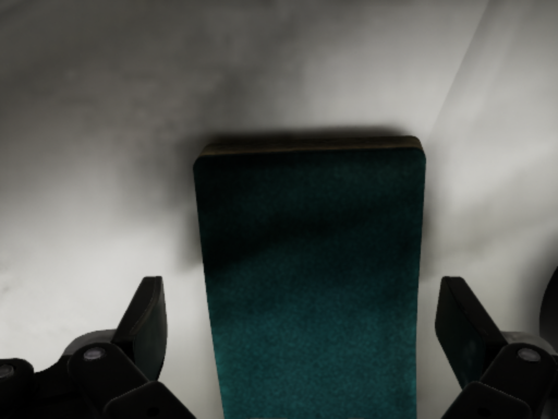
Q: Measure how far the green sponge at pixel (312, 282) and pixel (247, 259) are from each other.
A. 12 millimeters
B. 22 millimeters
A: B
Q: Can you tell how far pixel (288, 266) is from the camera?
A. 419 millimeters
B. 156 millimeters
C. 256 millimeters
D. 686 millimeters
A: B
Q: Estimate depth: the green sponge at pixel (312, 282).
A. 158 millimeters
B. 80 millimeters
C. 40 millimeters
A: A
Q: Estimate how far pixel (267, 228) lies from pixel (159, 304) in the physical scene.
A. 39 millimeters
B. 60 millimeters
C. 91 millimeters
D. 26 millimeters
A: A
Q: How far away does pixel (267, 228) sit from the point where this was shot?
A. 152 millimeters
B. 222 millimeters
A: A
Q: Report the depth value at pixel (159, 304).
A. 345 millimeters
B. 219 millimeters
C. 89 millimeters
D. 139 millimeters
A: D
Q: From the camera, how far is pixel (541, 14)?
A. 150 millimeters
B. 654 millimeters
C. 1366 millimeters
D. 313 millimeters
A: A
